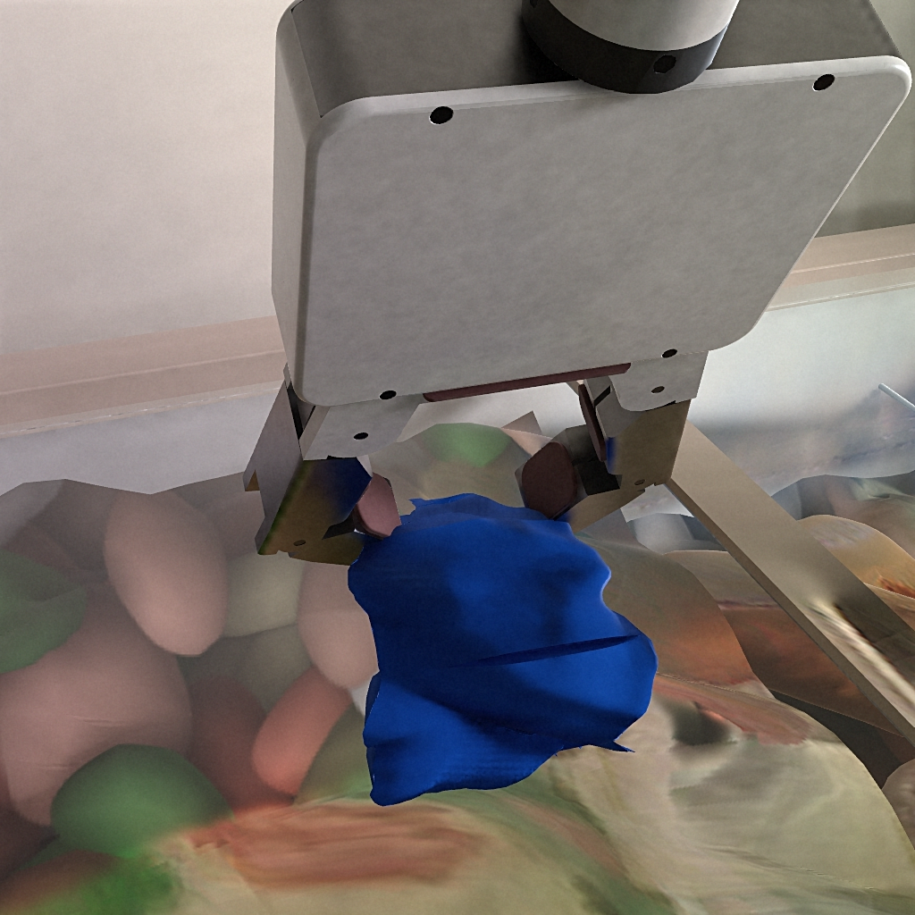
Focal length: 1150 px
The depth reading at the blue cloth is 44 cm.
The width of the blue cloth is 11 cm.
